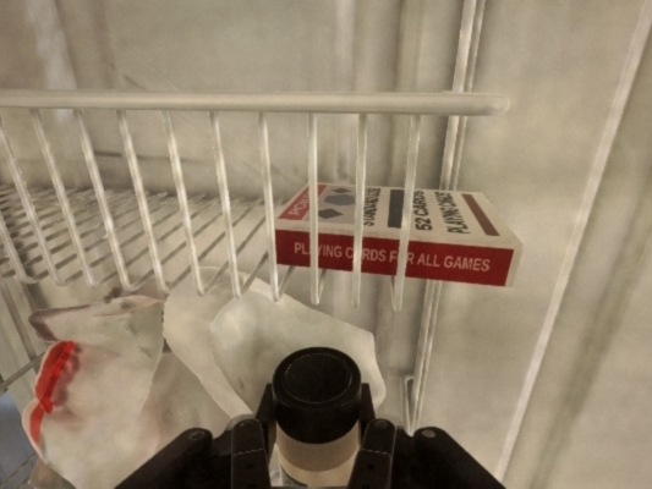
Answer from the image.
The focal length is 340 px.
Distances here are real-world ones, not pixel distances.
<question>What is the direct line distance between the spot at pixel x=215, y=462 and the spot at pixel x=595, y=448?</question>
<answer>That's roughly 302 millimeters.</answer>
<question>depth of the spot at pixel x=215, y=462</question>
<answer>About 135 millimeters.</answer>
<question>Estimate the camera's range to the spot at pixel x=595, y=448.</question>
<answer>272 millimeters.</answer>
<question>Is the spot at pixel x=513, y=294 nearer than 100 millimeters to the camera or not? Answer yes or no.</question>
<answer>no</answer>
